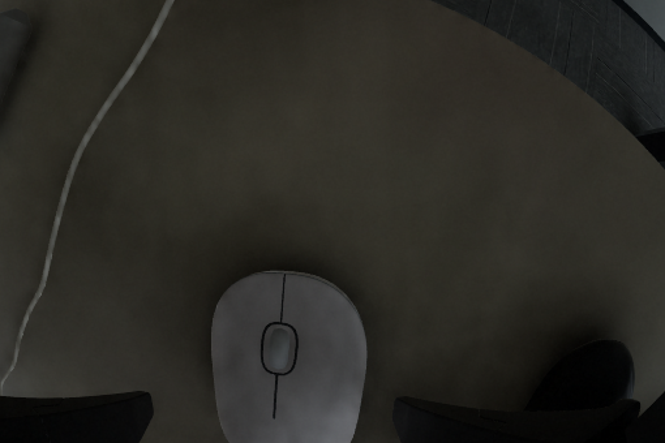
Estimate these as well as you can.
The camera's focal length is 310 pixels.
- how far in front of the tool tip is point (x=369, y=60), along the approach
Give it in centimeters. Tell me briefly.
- Depth-wise, along the approach, point (x=369, y=60) lies in front of the fingers by 0.6 cm.
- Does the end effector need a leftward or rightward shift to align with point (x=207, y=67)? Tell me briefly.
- With the gripper as reference, point (x=207, y=67) sits to the left.
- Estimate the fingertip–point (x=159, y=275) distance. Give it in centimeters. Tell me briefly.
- The gap from the gripper tips to point (x=159, y=275) is around 7.5 cm.
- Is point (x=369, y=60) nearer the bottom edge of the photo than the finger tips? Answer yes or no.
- No.
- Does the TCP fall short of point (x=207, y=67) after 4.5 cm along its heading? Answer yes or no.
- No.
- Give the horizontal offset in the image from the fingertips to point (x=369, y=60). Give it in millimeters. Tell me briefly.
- The lateral move that lines the hand up with point (x=369, y=60) is 36 mm right.
